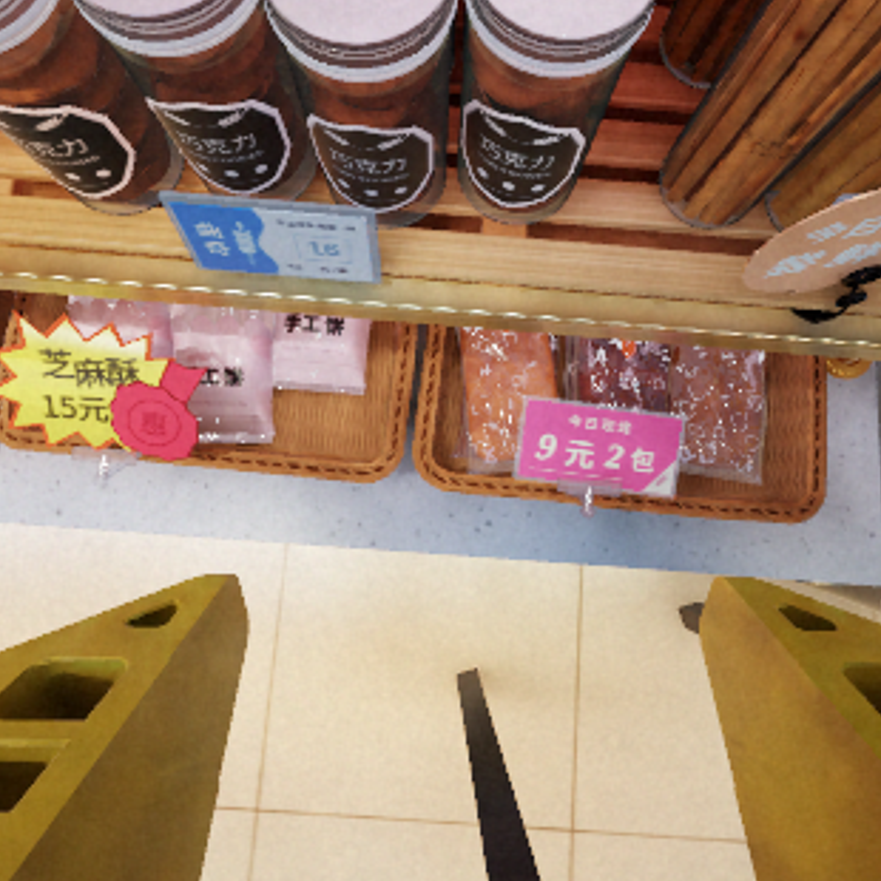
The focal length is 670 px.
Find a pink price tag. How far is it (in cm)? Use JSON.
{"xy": [584, 456], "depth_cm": 59.0}
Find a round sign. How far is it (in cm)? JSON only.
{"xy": [791, 265], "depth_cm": 30.9}
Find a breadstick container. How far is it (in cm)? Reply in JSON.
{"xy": [808, 66], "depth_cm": 23.5}
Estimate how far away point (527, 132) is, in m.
0.269
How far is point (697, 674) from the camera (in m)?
1.327
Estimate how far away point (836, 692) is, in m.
0.070
